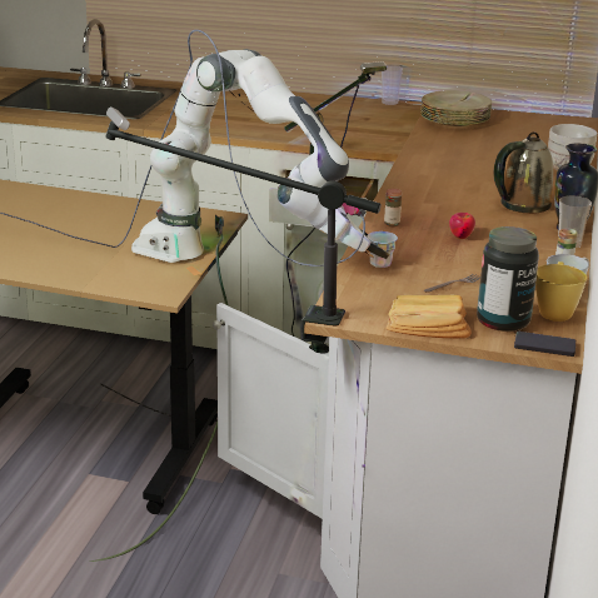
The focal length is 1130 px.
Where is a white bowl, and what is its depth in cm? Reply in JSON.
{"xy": [563, 135], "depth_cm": 382.1}
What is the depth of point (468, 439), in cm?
281.4
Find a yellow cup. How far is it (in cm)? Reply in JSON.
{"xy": [559, 285], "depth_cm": 275.2}
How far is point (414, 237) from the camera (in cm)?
330.7
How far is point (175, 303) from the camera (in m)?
3.232
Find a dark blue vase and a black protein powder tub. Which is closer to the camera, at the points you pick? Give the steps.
Dark blue vase: at (579, 182), depth ≈ 323.1 cm
Black protein powder tub: at (503, 277), depth ≈ 270.6 cm
Comparison: 270.6 < 323.1
Closer: black protein powder tub
